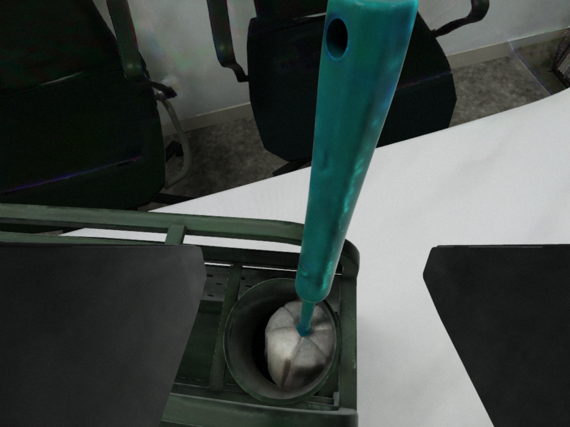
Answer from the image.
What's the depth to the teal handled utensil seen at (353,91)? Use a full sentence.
The camera is separated from the teal handled utensil seen at (353,91) by 9.4 cm.
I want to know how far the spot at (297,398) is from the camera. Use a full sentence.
The camera is separated from the spot at (297,398) by 19.7 cm.
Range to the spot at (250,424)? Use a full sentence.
Judging by eye, the spot at (250,424) is 14.1 cm from the camera.
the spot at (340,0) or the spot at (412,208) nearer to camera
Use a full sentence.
Between the spot at (412,208) and the spot at (340,0), the nearer to the camera turns out to be the spot at (340,0).
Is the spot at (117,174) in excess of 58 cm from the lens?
Yes.
